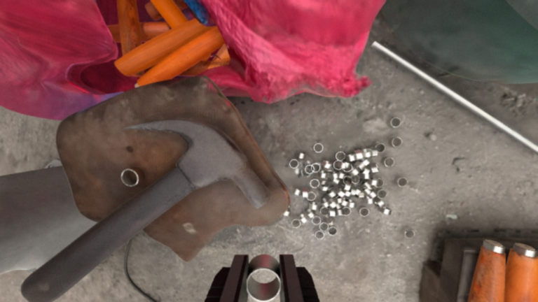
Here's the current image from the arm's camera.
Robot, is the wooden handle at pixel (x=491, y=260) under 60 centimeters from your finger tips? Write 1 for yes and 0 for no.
1

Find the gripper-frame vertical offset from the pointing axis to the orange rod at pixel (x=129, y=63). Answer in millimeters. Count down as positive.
-184

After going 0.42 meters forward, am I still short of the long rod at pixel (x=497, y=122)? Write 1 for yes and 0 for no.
0

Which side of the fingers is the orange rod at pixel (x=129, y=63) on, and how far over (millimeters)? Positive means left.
203

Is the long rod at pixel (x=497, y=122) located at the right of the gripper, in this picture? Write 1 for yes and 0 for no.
1

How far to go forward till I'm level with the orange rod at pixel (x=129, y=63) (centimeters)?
16.9

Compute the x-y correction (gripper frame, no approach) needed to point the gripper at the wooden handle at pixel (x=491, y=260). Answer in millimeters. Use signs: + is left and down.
-309, 96

